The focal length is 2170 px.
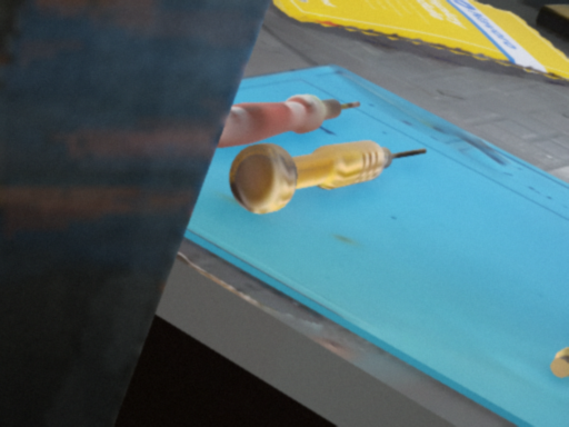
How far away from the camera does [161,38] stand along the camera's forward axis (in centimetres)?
49.7

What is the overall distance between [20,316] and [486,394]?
0.476ft

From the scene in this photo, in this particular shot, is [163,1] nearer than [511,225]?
Yes

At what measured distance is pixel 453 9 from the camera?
98.3 cm

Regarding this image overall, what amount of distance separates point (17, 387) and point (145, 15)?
0.320ft

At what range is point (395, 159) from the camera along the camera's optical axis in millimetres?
762

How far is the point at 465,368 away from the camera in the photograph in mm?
603

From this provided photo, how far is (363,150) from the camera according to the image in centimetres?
71.0

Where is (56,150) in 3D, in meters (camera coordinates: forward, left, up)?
(0.489, 0.051, 0.014)

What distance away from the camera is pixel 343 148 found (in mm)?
699

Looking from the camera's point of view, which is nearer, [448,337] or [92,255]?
[92,255]

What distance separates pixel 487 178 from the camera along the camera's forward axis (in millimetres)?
781

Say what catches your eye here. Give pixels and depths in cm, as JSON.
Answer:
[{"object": "gold screwdriver", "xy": [259, 179], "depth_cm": 65.4}, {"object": "red screwdriver", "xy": [296, 109], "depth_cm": 73.6}]

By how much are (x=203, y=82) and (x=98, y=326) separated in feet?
0.218

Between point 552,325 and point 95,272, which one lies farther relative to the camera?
point 552,325

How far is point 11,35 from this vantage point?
0.460m

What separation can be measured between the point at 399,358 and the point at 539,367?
4.9cm

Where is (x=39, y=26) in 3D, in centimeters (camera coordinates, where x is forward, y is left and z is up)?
(46.4, 5.2, 4.0)
